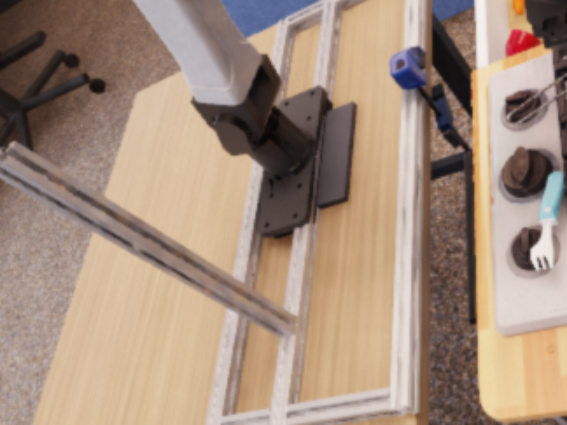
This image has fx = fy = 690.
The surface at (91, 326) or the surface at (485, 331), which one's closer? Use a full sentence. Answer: Between the surface at (91, 326) and the surface at (485, 331), the nearer to the camera turns out to be the surface at (485, 331).
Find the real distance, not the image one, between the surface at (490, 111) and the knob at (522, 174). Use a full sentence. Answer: distance from the surface at (490, 111) to the knob at (522, 174) is roughly 11.4 centimetres
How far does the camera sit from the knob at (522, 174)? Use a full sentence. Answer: The range from the camera to the knob at (522, 174) is 58.3 centimetres.
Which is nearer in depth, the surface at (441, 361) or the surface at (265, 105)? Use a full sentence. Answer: Out of the surface at (441, 361) and the surface at (265, 105), closest to the camera is the surface at (265, 105).
